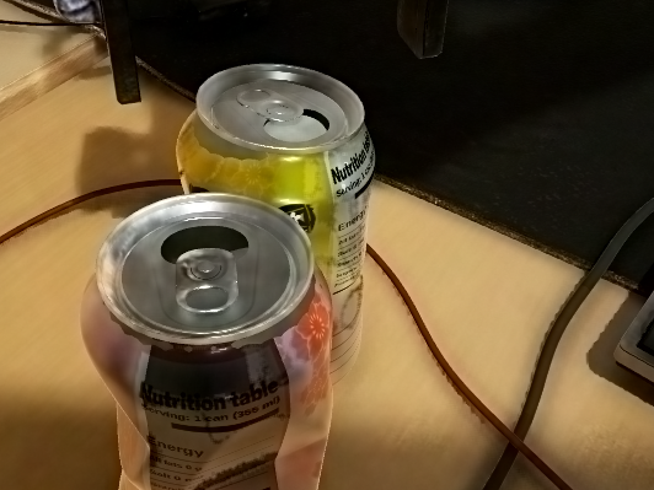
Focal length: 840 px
> Compute the depth of the black inline switch at <224, 3> in camera coordinates.
Approximately 51.2 centimetres
> Say how far the keyboard cable at <553, 338> is from the soda can at <176, 279>.
Approximately 19.5 centimetres
> How far are the black inline switch at <224, 3> and pixel <366, 64> from each other?
Approximately 9.8 centimetres
> Tell me the distance between the camera and the soda can at <176, 279>.
Approximately 20.1 centimetres
> how far away is the keyboard cable at <553, 338> from the camera in this shot
Approximately 34.6 centimetres
